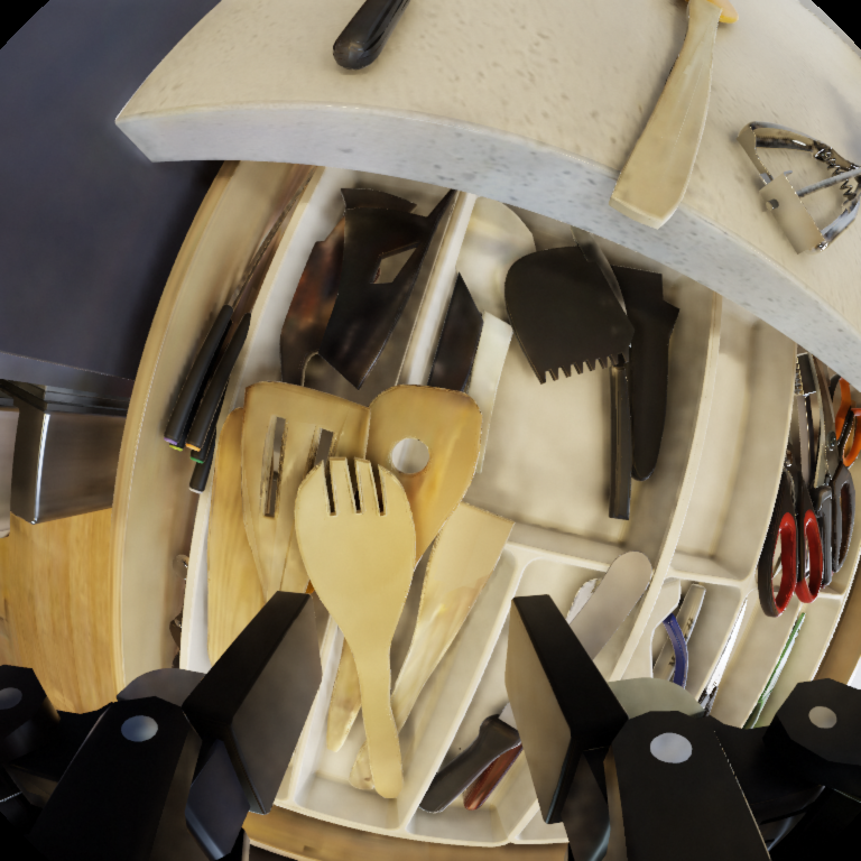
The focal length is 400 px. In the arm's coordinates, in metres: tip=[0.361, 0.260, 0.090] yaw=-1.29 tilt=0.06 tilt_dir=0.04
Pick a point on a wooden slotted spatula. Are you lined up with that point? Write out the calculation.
Wooden slotted spatula: at (370, 585)
Going straight down, the gripper lands at: (419, 515)
Gap right in the image ≈ -0.027 m
Gap up in the image ≈ -0.038 m
Image right, in the arm's axes = (cos(yaw), sin(yaw)) = (cos(-1.29), sin(-1.29)) = (0.277, -0.961)
Image up, in the arm's axes = (-sin(yaw), cos(yaw)) = (0.961, 0.277)
Move = gap right * image right + gap up * image up = -0.027 * (0.277, -0.961) + (-0.038) * (0.961, 0.277) = (-0.044, 0.015) m
New position = tip + move = (0.361, 0.260) + (-0.044, 0.015) = (0.317, 0.275) m
Length of the move = sqrt((-0.044)^2 + 0.015^2) = 0.046 m
Lined up (within 0.02 m)? 0.046 >= 0.02, so no
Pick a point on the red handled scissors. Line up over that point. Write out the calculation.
Red handled scissors: at (794, 512)
Going straight down, the gripper lands at: (419, 515)
Gap right in the image ≈ 0.289 m
Gap up in the image ≈ -0.021 m
Image right, in the arm's axes = (cos(yaw), sin(yaw)) = (cos(-1.29), sin(-1.29)) = (0.277, -0.961)
Image up, in the arm's axes = (-sin(yaw), cos(yaw)) = (0.961, 0.277)
Move = gap right * image right + gap up * image up = 0.289 * (0.277, -0.961) + (-0.021) * (0.961, 0.277) = (0.060, -0.284) m
New position = tip + move = (0.361, 0.260) + (0.060, -0.284) = (0.421, -0.024) m
Length of the move = sqrt(0.060^2 + (-0.284)^2) = 0.290 m
Already lined up (within 0.02 m)? 0.290 >= 0.02, so no
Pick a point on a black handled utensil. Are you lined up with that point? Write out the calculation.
Black handled utensil: at (613, 596)
Going straight down, the gripper lands at: (419, 515)
Gap right in the image ≈ 0.114 m
Gap up in the image ≈ -0.055 m
Image right, in the arm's axes = (cos(yaw), sin(yaw)) = (cos(-1.29), sin(-1.29)) = (0.277, -0.961)
Image up, in the arm's axes = (-sin(yaw), cos(yaw)) = (0.961, 0.277)
Move = gap right * image right + gap up * image up = 0.114 * (0.277, -0.961) + (-0.055) * (0.961, 0.277) = (-0.021, -0.125) m
New position = tip + move = (0.361, 0.260) + (-0.021, -0.125) = (0.340, 0.135) m
Length of the move = sqrt((-0.021)^2 + (-0.125)^2) = 0.127 m
Lined up (within 0.02 m)? 0.127 >= 0.02, so no
